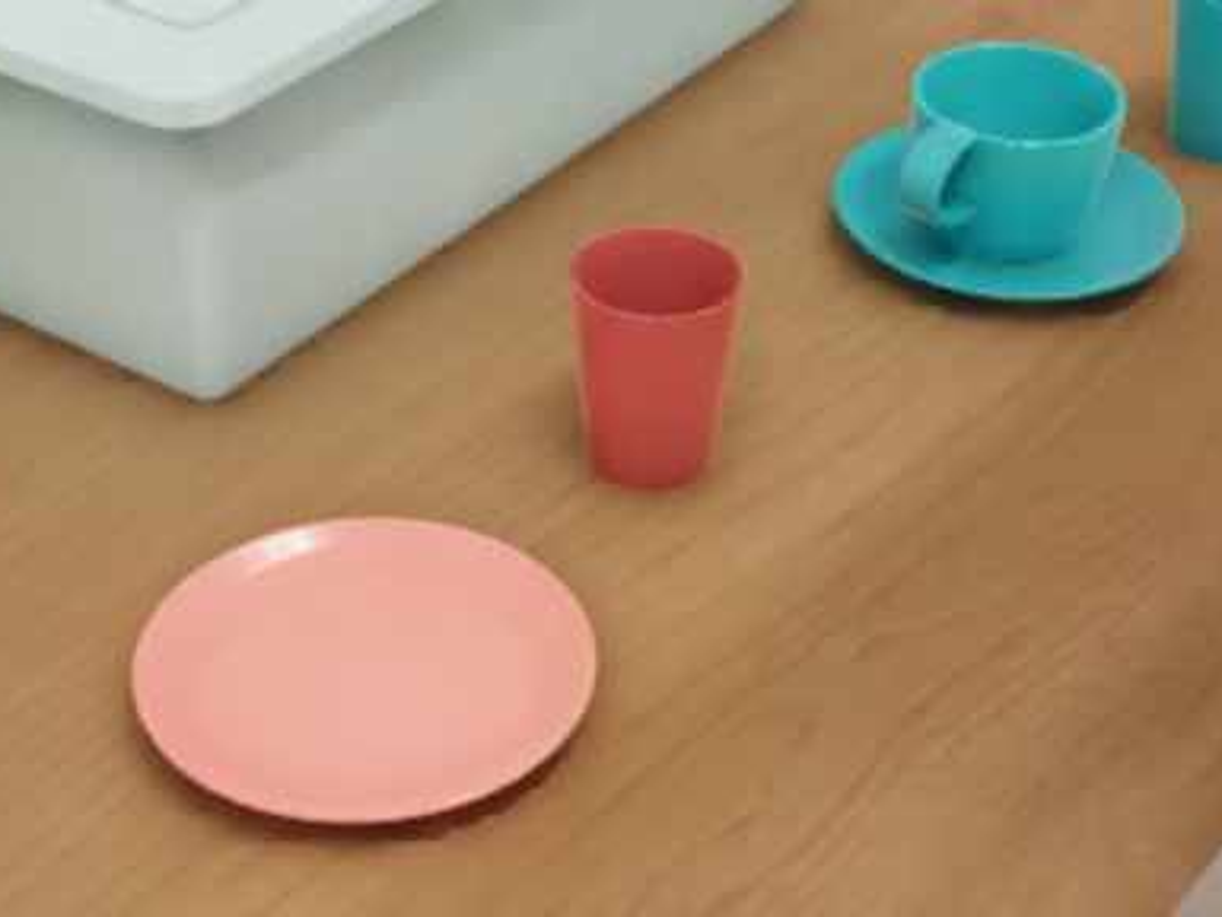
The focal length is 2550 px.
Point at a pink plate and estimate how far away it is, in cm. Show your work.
Pixel: (335, 714)
Endpoints: (134, 671), (594, 671)
Size in pixels = 594 − 134 = 460 px
Physical size ≈ 9.8 cm
Distance from the camera = focal length × physical size / size in pixels = 2550 × 9.8 / 460 = 54.3 cm
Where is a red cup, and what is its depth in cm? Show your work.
Pixel: (650, 300)
Endpoints: (657, 226), (657, 489)
Size in pixels = 489 − 226 = 263 px
Physical size ≈ 6.4 cm
Distance from the camera = focal length × physical size / size in pixels = 2550 × 6.4 / 263 = 62.1 cm
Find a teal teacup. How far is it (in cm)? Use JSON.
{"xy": [1023, 132], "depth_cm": 73.1}
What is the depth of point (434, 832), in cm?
52.4
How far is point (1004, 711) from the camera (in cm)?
56.1
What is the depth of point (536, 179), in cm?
73.6
